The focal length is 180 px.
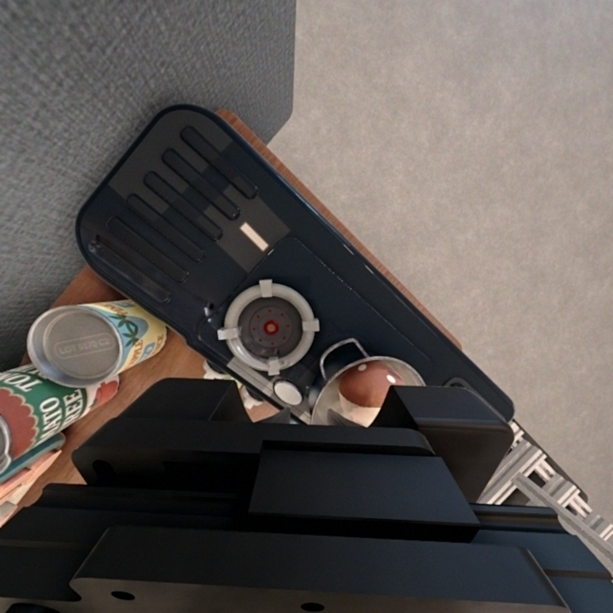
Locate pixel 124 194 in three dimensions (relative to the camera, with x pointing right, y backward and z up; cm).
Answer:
(-14.4, -14.4, 8.9)

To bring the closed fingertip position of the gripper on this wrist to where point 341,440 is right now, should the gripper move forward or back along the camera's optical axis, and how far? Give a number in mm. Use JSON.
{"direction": "back", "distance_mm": 110}

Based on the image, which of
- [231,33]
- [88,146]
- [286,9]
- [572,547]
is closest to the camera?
[572,547]

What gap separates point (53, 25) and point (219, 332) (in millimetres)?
181

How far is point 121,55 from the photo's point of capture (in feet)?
0.377

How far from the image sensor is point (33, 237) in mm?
142

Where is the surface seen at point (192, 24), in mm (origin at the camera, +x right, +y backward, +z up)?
(-82, -131, 203)

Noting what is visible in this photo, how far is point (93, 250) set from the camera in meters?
0.145

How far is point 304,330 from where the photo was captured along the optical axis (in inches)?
6.43

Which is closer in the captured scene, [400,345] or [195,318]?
[195,318]

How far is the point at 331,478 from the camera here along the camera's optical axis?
0.087 ft

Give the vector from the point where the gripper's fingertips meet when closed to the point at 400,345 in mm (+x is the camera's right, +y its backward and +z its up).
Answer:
(92, -41, 43)

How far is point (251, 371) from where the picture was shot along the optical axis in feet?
0.553

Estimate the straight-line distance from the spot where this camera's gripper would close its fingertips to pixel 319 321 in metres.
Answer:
0.075

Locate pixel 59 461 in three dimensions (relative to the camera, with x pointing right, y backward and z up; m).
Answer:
(-0.281, -0.207, -0.177)

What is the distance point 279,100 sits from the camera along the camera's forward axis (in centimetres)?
25.0

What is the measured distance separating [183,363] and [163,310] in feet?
0.268

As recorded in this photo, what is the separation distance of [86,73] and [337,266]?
0.200 metres

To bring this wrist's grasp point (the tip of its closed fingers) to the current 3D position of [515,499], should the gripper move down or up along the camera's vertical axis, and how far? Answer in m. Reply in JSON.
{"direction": "down", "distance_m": 0.274}

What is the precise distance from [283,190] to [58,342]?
22.1 cm

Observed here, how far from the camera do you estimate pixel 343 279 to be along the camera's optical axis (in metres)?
0.170

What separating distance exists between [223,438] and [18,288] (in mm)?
273

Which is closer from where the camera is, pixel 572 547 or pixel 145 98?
pixel 572 547

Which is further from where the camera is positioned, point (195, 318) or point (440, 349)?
point (440, 349)

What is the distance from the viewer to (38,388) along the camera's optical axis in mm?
141

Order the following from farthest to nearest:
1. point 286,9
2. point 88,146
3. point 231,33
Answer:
point 286,9 > point 231,33 > point 88,146

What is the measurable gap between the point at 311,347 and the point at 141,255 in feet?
0.538
